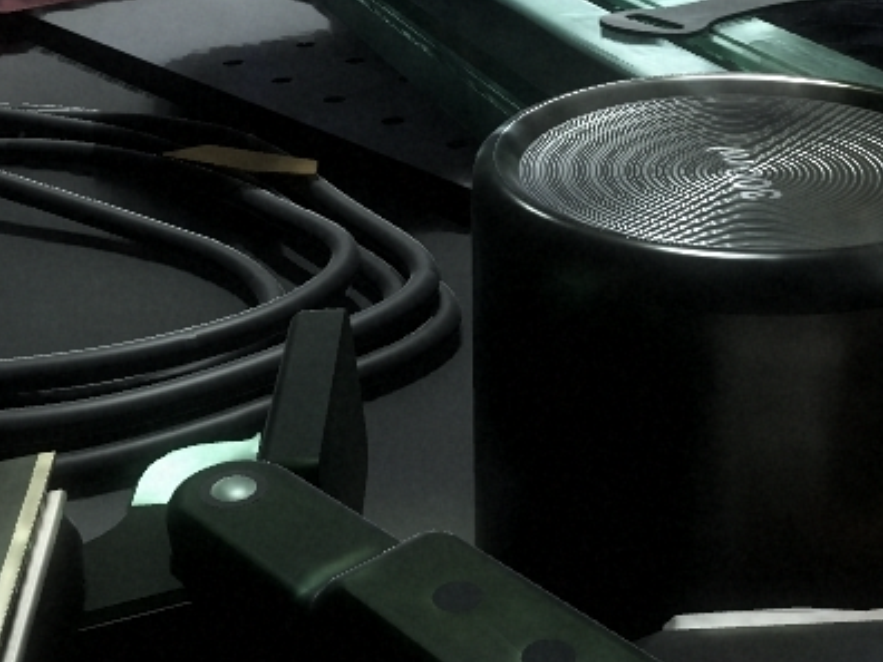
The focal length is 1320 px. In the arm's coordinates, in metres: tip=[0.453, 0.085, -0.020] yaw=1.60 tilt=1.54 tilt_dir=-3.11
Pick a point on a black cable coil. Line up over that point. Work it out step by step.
Black cable coil: pixel (224, 386)
Where the gripper would land: (685, 561)
Error right in the picture ≈ -0.071 m
Error up in the picture ≈ 0.039 m
Picture right, in the arm's axes = (cos(yaw), sin(yaw)) = (cos(1.60), sin(1.60)) = (-0.029, 1.000)
Picture up, in the arm's axes = (-sin(yaw), cos(yaw)) = (-1.000, -0.029)
Move = error right × picture right + error up × picture up = -0.071 × (-0.029, 1.000) + 0.039 × (-1.000, -0.029) = (-0.037, -0.072) m
Goal = tip + move = (0.453, 0.085) + (-0.037, -0.072) = (0.416, 0.013) m
Distance to move = √((-0.037)² + (-0.072)²) = 0.081 m
Lined up to begin with (within 0.02 m)? 0.081 ≥ 0.02, so no
